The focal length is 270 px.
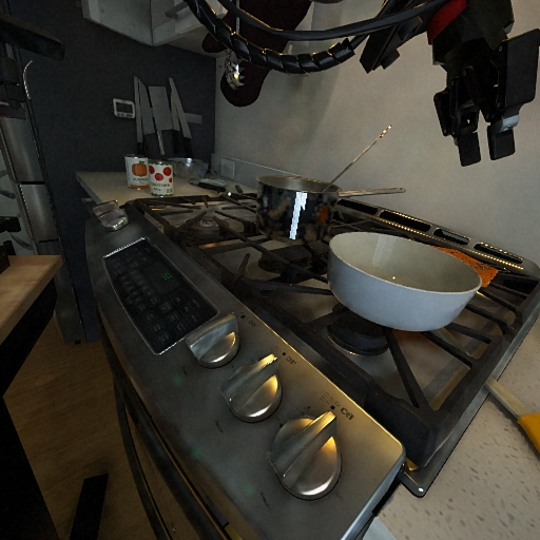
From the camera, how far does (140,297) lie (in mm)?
403

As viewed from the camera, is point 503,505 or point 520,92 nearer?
point 503,505

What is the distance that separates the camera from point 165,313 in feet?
1.205

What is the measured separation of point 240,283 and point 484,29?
1.239 feet

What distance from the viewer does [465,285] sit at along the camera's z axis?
1.108ft

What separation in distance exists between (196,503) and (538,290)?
1.986ft

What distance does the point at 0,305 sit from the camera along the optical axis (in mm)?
385

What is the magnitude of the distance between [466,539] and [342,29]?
0.343 metres

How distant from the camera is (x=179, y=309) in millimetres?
369

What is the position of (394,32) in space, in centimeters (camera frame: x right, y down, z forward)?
(12.8, -24.4, 28.1)

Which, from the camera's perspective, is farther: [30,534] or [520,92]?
[30,534]

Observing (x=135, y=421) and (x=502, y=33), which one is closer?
(x=502, y=33)

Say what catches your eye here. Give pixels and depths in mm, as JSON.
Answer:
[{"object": "steel pot", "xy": [302, 219], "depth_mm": 501}, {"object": "white bowl", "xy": [375, 269], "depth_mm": 440}, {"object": "range knob", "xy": [308, 476], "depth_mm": 188}, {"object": "kitchen timer", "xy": [119, 109], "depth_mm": 1140}]

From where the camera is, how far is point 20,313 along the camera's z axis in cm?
39.3

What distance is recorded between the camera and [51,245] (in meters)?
1.221

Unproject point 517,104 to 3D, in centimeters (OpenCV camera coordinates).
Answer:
(24.0, -16.0, 26.6)

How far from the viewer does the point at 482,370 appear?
0.278 metres

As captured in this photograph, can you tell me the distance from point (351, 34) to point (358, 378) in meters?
0.260
